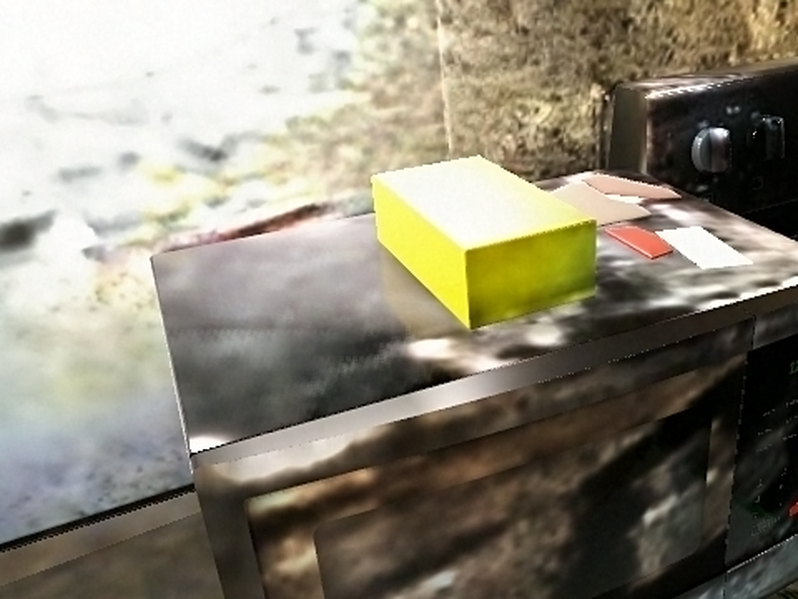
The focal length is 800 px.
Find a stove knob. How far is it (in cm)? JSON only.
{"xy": [712, 143], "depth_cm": 81.9}
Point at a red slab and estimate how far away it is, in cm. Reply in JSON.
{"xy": [642, 242], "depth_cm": 59.3}
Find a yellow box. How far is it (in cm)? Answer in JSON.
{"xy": [489, 257], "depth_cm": 47.3}
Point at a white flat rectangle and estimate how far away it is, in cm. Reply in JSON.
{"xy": [694, 243], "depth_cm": 59.0}
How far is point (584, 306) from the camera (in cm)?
51.1
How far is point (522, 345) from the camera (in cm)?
47.0
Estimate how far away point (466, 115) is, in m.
0.809
